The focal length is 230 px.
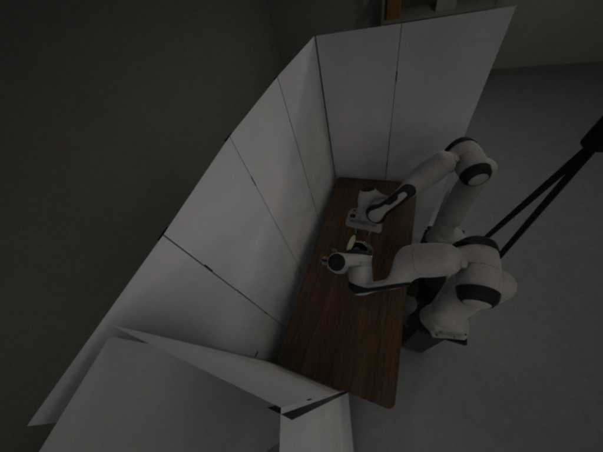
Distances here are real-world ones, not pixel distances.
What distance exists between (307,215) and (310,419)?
46.55 inches

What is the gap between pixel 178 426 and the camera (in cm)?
64.8

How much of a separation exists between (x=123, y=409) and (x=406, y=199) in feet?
3.616

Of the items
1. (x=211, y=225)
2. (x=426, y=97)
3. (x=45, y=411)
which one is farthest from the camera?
(x=426, y=97)

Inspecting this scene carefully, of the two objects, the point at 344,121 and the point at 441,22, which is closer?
the point at 441,22

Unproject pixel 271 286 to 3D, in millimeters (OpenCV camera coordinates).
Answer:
(-163, 328, 1244)

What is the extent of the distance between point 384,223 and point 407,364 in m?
1.071

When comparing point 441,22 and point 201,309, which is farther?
point 441,22

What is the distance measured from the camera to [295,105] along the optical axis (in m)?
1.135

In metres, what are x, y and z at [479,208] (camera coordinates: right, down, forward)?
(1.750, -0.171, 2.268)

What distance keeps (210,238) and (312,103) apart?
96.1cm

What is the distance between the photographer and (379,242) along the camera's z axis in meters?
1.479

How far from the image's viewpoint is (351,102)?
53.09 inches

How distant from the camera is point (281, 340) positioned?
4.944 feet

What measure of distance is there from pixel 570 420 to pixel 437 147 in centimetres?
182.2

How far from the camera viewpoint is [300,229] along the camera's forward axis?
1.522 meters

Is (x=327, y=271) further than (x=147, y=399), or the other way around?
(x=327, y=271)

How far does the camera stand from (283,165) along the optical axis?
1153mm

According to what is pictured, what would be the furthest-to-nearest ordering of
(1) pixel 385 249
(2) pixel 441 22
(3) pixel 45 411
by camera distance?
(1) pixel 385 249 > (2) pixel 441 22 > (3) pixel 45 411

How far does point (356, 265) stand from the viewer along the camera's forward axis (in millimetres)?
915

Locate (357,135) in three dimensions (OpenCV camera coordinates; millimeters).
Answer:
(369, -593, 1515)

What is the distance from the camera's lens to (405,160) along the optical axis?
1554 mm

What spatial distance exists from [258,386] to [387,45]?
1.393 meters
